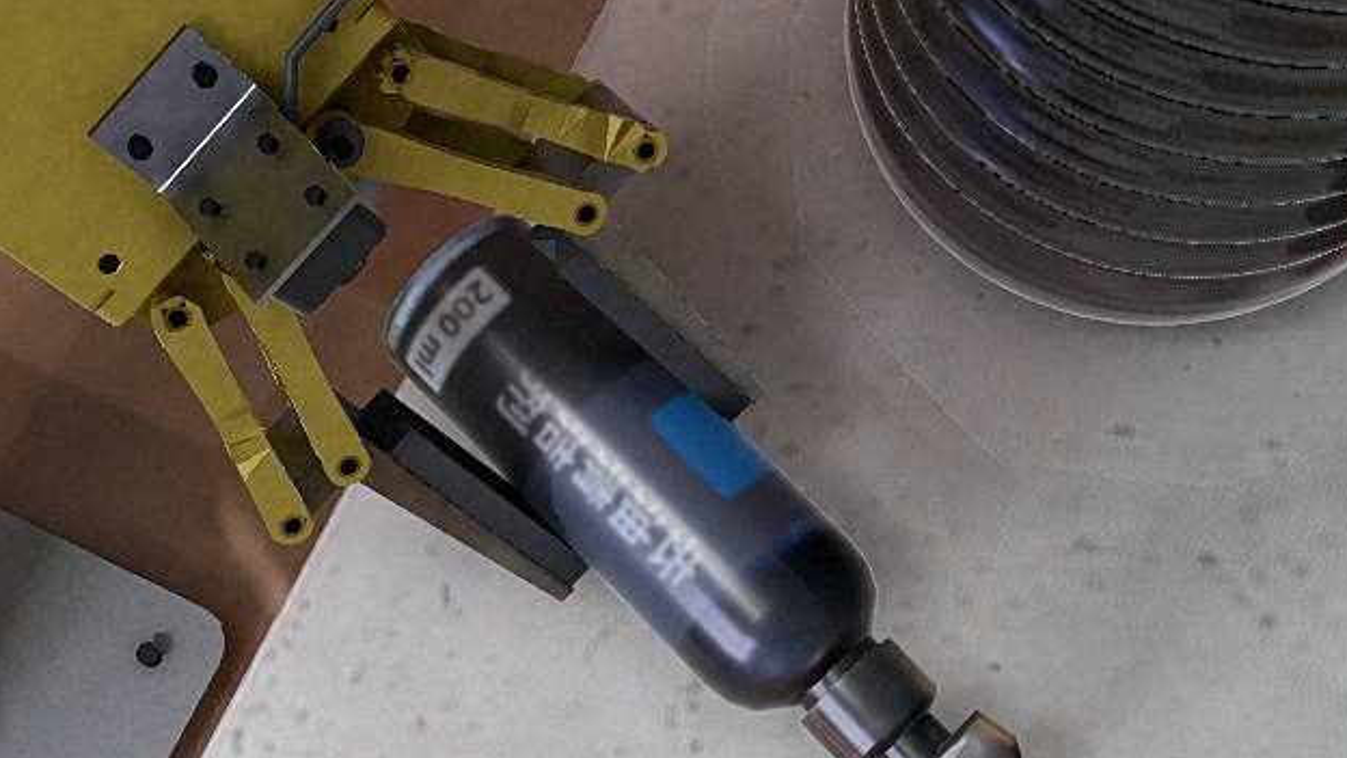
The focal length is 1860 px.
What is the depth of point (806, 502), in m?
0.439
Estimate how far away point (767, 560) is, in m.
0.424
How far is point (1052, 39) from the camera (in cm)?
37.6
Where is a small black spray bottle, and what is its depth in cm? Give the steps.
Position in the image: (732, 560)
Endpoints: (426, 261), (841, 676)
Apparent span = √((841 − 426)² + (676 − 261)²) = 587 px
True span ≈ 14.0 cm
Depth = focal length × true span / apparent span = 1860 × 14.0 / 587 = 44.4 cm
